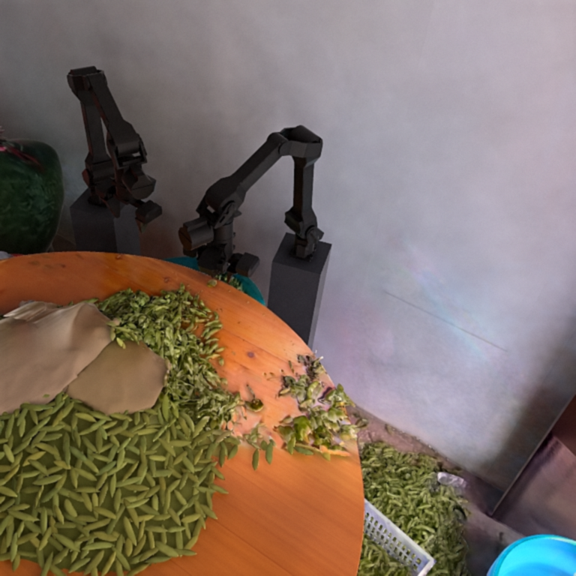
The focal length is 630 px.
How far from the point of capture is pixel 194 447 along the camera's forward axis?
1.279 metres

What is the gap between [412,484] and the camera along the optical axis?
6.902 feet

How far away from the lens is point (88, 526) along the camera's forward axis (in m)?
1.120

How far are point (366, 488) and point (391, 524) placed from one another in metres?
0.252

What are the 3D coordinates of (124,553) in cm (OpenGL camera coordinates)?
(-29.2, -47.5, -112.2)

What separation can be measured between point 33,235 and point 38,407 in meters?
1.259

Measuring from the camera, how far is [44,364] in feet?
4.191

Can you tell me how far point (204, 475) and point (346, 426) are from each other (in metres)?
0.325

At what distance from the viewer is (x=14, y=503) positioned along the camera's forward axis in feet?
3.720

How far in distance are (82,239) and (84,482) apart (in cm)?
93.0

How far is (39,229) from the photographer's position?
2.322 meters

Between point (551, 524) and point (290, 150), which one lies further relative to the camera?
point (551, 524)

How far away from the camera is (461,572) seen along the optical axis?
75.30 inches

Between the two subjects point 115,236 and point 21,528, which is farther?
point 115,236

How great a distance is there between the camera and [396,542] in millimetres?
1837

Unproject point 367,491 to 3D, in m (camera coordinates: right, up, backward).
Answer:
(0.260, -0.668, -2.056)

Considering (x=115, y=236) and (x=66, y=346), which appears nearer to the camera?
(x=66, y=346)
